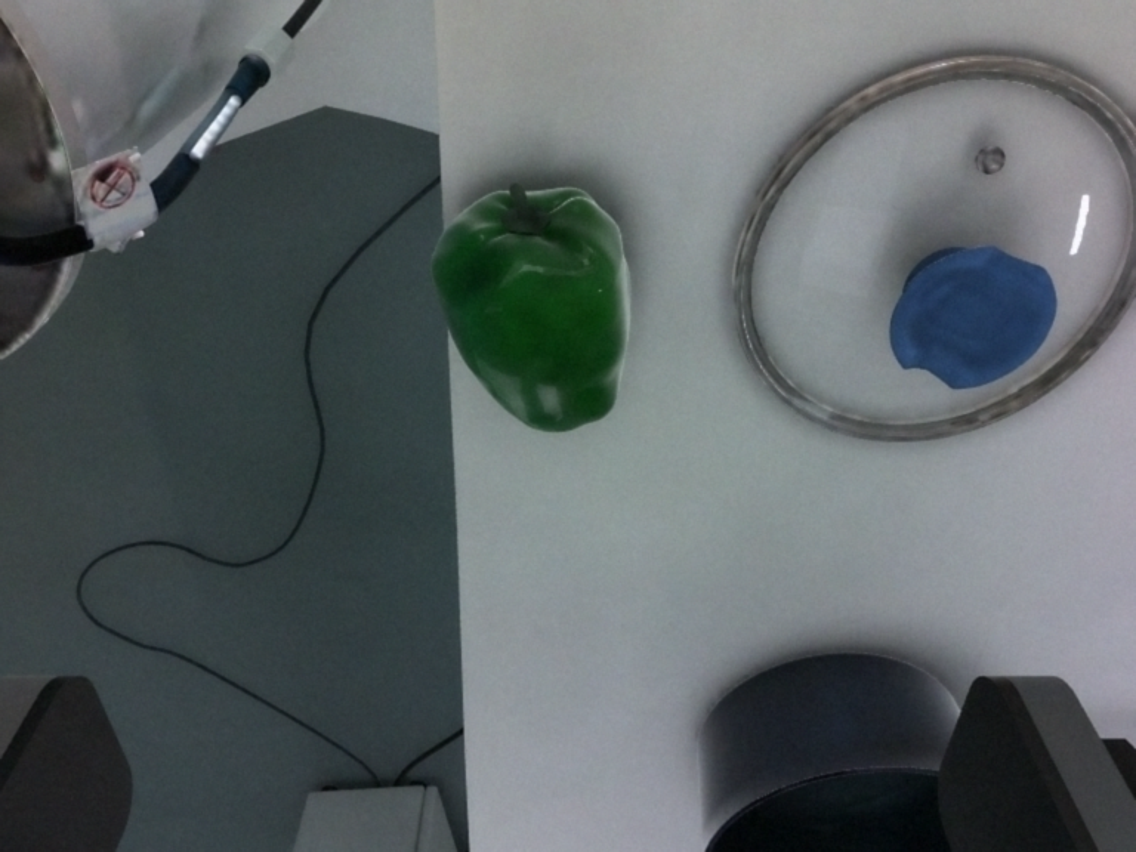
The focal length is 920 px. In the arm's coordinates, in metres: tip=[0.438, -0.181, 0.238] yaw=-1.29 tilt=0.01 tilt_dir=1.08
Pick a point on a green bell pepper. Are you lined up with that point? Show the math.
Green bell pepper: pixel (543, 354)
Going straight down, the gripper lands at: (563, 53)
Gap right in the image ≈ -0.007 m
Gap up in the image ≈ -0.088 m
Image right, in the arm's axes = (cos(yaw), sin(yaw)) = (cos(-1.29), sin(-1.29)) = (0.277, -0.961)
Image up, in the arm's axes = (-sin(yaw), cos(yaw)) = (0.961, 0.277)
Move = gap right × image right + gap up × image up = -0.007 × (0.277, -0.961) + (-0.088) × (0.961, 0.277) = (-0.087, -0.018) m
Goal = tip + move = (0.438, -0.181) + (-0.087, -0.018) = (0.351, -0.199) m
Distance to move = √((-0.087)² + (-0.018)²) = 0.089 m
Lined up (within 0.02 m)? 0.089 ≥ 0.02, so no
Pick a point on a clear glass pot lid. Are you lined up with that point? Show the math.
Clear glass pot lid: pixel (988, 240)
Going straight down, the gripper lands at: (563, 53)
Gap right in the image ≈ 0.166 m
Gap up in the image ≈ -0.063 m
Image right, in the arm's axes = (cos(yaw), sin(yaw)) = (cos(-1.29), sin(-1.29)) = (0.277, -0.961)
Image up, in the arm's axes = (-sin(yaw), cos(yaw)) = (0.961, 0.277)
Move = gap right × image right + gap up × image up = 0.166 × (0.277, -0.961) + (-0.063) × (0.961, 0.277) = (-0.015, -0.177) m
Goal = tip + move = (0.438, -0.181) + (-0.015, -0.177) = (0.423, -0.358) m
Distance to move = √((-0.015)² + (-0.177)²) = 0.178 m
Lined up (within 0.02 m)? 0.178 ≥ 0.02, so no
